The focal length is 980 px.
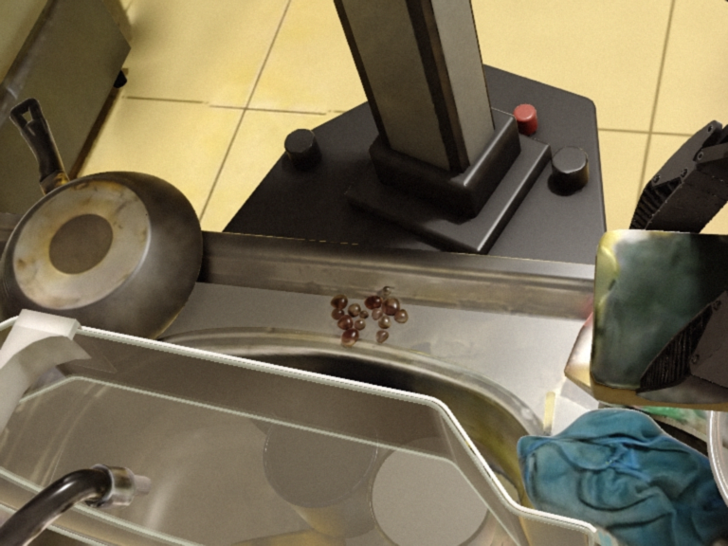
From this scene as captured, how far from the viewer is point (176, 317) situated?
883 millimetres

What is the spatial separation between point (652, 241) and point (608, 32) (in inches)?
64.02

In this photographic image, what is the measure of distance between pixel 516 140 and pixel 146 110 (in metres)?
1.038

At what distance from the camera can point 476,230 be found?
4.726 ft

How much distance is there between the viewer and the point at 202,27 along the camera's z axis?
2.299 m

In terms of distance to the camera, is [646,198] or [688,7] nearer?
[646,198]

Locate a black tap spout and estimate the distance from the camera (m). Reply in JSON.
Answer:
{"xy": [117, 485], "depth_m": 0.555}

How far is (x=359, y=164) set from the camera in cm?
159.6

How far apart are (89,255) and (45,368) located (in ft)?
0.411

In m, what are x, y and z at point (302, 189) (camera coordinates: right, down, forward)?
(-0.099, -0.136, 1.597)

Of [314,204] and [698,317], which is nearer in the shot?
[698,317]

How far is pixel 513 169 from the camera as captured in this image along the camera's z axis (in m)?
1.483

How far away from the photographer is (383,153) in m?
1.456

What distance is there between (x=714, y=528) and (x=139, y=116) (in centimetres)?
178.3

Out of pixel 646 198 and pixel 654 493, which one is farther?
pixel 654 493

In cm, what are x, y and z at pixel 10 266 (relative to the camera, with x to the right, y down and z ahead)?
(-32.3, -0.6, 89.9)

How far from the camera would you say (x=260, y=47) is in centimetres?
221.8

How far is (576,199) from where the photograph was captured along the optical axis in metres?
1.464
